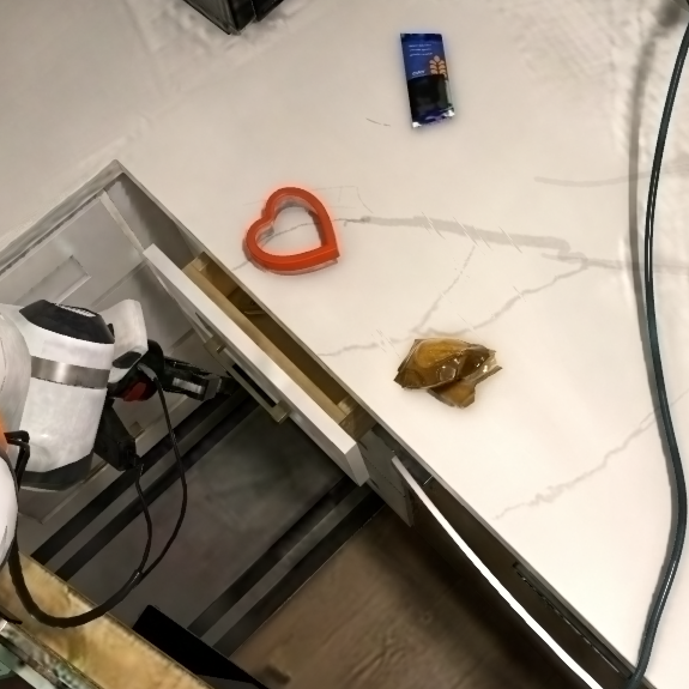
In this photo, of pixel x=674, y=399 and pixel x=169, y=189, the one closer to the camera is pixel x=674, y=399.
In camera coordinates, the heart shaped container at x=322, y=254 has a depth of 0.985 m.
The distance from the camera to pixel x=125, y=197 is 1.230 m.
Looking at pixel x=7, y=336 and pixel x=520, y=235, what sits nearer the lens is pixel x=7, y=336.
